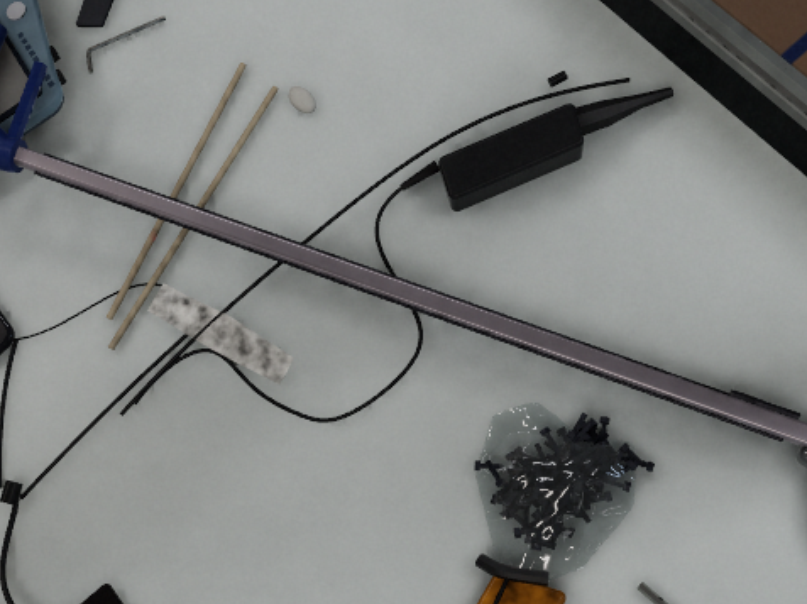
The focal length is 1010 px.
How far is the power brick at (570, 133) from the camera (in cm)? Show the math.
Real span ≈ 18.6 cm
Edges: (445, 186), (673, 90)
Span in the image = √((673 - 445)² + (186 - 90)²) = 247 px
Depth = focal length · real span / span in the image = 1010 · 18.6 / 247 = 76.1 cm
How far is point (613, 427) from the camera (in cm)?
71.2
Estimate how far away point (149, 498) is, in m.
0.769
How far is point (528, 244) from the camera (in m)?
0.760
